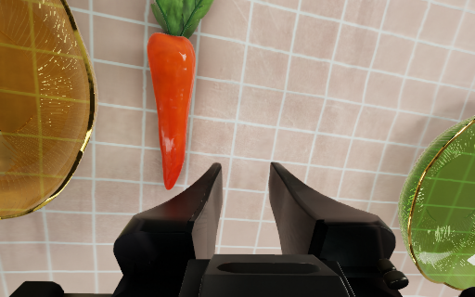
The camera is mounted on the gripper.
> Pixel 108,177 sits on which side of the fingers, left or right?
(a) left (b) right
a
> how far is pixel 305,144 away from the gripper tips
(a) 11 cm (b) 19 cm (c) 32 cm (d) 7 cm
a
> how much sideways and how much vertical for the gripper to target pixel 86,26
(a) left: 14 cm / up: 10 cm (b) right: 14 cm / up: 10 cm (c) left: 14 cm / down: 10 cm (d) right: 14 cm / down: 10 cm
a
> Suppose you drive the end effector forward by 6 cm. Would you still come up short of pixel 86,26?
(a) Yes (b) No
a
